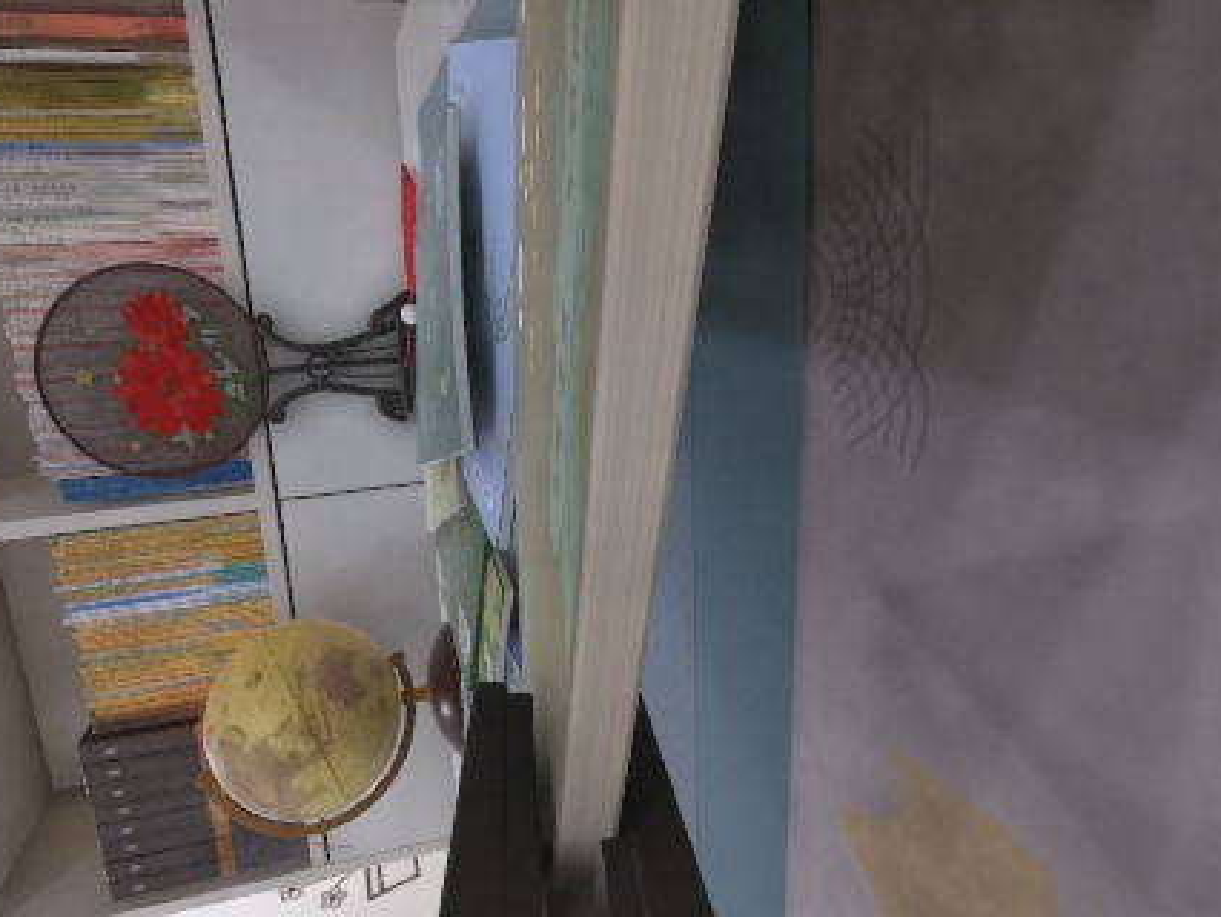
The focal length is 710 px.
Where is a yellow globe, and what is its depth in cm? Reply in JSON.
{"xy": [273, 755], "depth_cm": 67.3}
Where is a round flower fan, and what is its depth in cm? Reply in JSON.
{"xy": [167, 365], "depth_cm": 73.6}
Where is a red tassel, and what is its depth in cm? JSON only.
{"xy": [411, 285], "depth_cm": 74.9}
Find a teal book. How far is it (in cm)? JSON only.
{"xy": [454, 351], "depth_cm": 34.1}
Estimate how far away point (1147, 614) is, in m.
0.090
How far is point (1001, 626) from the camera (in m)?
0.111
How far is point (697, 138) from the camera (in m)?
0.037
